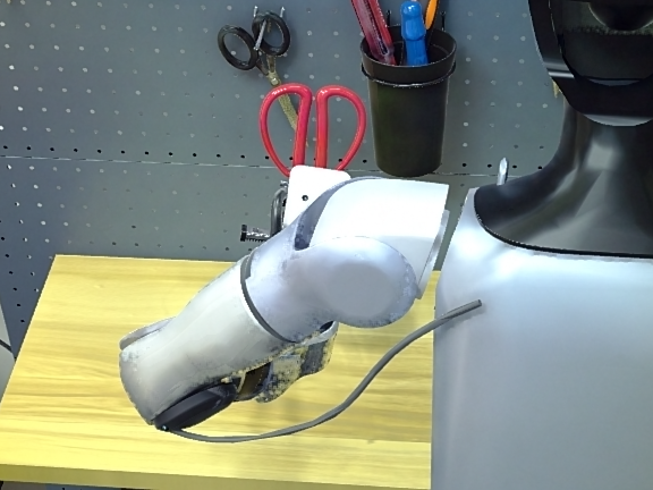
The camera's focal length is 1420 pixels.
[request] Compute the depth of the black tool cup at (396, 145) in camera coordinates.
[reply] 1.29 metres.
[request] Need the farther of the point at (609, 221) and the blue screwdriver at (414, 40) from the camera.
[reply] The blue screwdriver at (414, 40).
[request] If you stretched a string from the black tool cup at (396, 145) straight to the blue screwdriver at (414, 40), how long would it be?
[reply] 0.10 metres.
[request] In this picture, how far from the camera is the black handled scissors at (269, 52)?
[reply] 1.33 metres.
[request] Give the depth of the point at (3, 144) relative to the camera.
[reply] 1.48 metres.
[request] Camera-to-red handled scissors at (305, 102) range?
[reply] 1.24 metres.
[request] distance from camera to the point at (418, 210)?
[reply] 0.84 metres.
